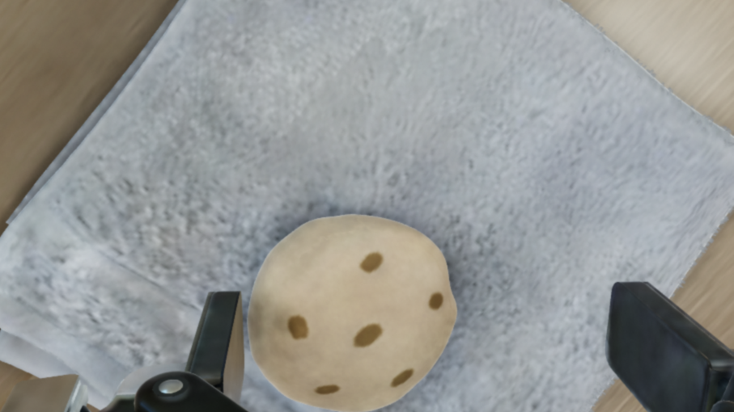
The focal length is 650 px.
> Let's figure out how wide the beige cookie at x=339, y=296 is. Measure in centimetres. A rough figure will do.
5 cm
